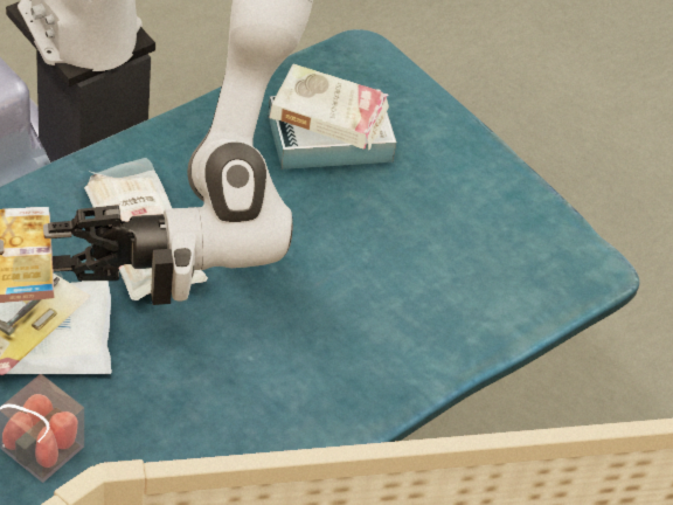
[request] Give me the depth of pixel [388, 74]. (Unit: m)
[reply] 3.0 m.
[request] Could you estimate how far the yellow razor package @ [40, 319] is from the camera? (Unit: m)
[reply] 2.5 m.
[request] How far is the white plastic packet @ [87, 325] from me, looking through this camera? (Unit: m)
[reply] 2.5 m.
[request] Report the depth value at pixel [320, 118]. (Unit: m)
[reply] 2.8 m.
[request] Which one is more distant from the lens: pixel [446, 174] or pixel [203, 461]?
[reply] Pixel [446, 174].
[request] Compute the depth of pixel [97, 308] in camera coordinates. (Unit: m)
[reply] 2.6 m.
